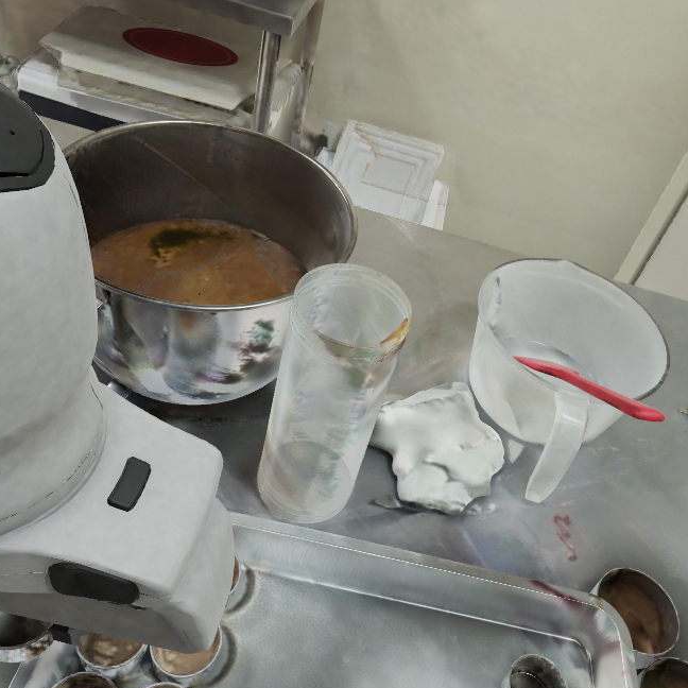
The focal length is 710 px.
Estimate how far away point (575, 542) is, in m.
0.597
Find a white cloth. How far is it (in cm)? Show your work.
Position in the image: (420, 440)
Endpoints: (409, 397), (469, 502)
Apparent size = √((469 − 409)² + (502 − 397)²) = 121 px
Physical size ≈ 10.6 cm
Depth = focal length × physical size ÷ apparent size = 710 × 10.6 ÷ 121 = 62.2 cm
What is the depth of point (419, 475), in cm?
58.0
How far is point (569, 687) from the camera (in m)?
0.503
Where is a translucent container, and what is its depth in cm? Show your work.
Position in the image: (347, 310)
Endpoints: (277, 380), (381, 408)
Apparent size = √((381 − 277)² + (408 − 380)²) = 108 px
Physical size ≈ 7.2 cm
Depth = focal length × physical size ÷ apparent size = 710 × 7.2 ÷ 108 = 47.3 cm
